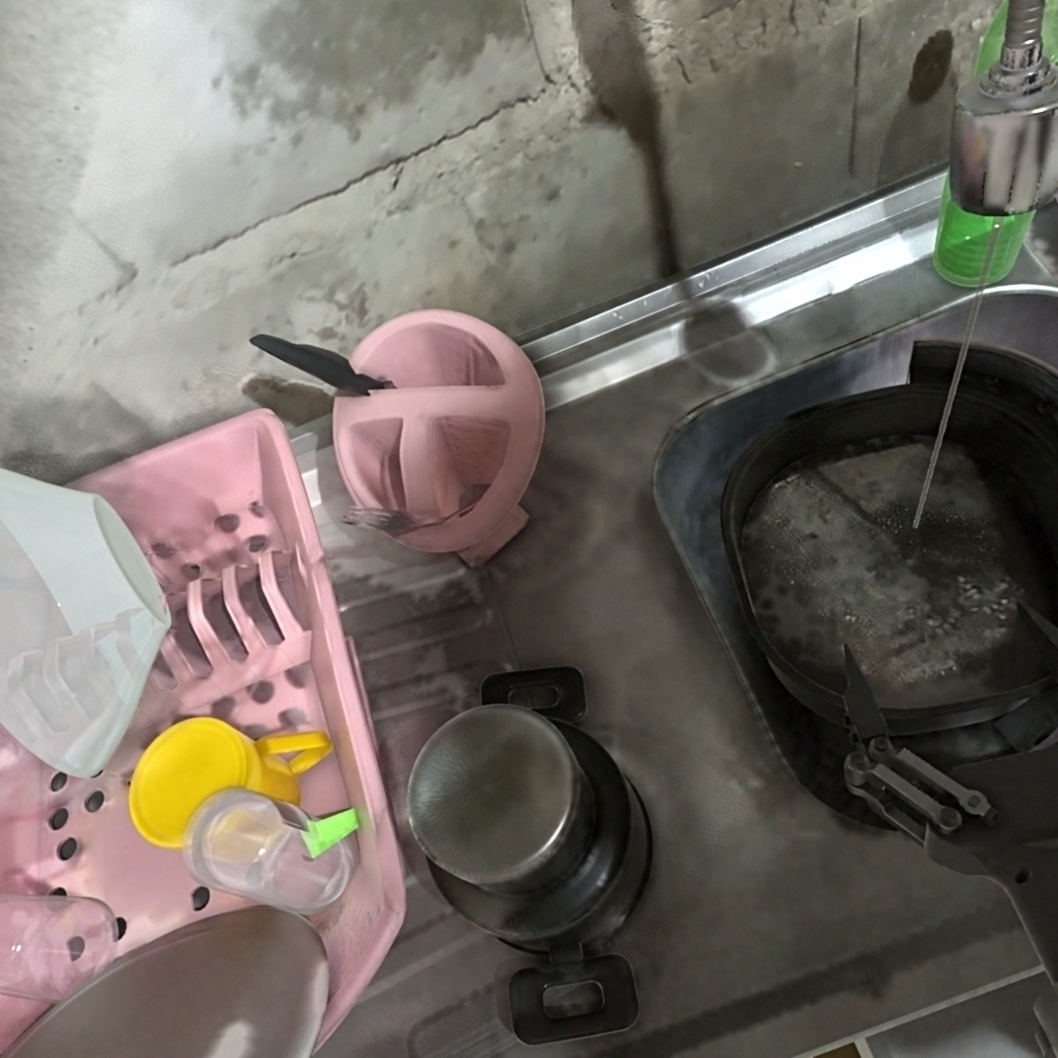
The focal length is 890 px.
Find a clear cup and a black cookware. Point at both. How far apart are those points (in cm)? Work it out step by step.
Clear cup: at (250, 855), depth ~ 47.6 cm
Black cookware: at (572, 858), depth ~ 46.3 cm
Gap in the image plane ~ 17.2 cm
Depth gap = 47.6 - 46.3 = 1.3 cm
Total distance = sqrt(gap in the image plane**2 + depth gap**2) = sqrt(17.2**2 + 1.3**2) = 17.2 cm
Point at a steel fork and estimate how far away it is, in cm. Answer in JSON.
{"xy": [400, 522], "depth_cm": 56.5}
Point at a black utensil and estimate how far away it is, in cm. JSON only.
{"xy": [291, 353], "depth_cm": 58.6}
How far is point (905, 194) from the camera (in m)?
0.719
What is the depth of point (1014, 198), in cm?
39.0
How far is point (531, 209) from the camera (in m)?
0.644
